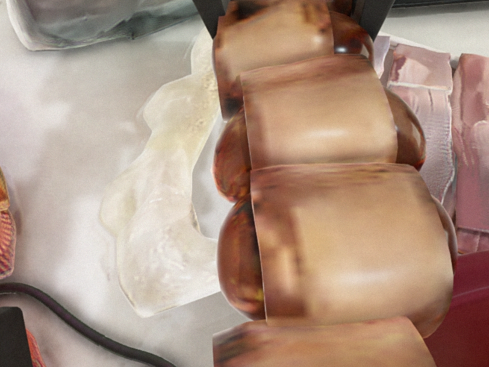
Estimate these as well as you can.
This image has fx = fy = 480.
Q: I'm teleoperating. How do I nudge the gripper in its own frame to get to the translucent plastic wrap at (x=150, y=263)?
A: 2.5 in left / 3.1 in down / 5.7 in forward
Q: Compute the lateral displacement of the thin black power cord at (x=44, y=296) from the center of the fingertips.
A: 4.9 in left
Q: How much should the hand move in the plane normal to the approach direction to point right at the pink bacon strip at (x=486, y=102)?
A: 5.4 in right / 0.8 in down
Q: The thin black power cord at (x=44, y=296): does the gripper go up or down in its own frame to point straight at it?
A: down
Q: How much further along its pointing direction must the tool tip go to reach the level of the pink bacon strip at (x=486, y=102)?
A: 9.6 in
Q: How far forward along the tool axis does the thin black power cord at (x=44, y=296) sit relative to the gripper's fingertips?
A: 5.9 in
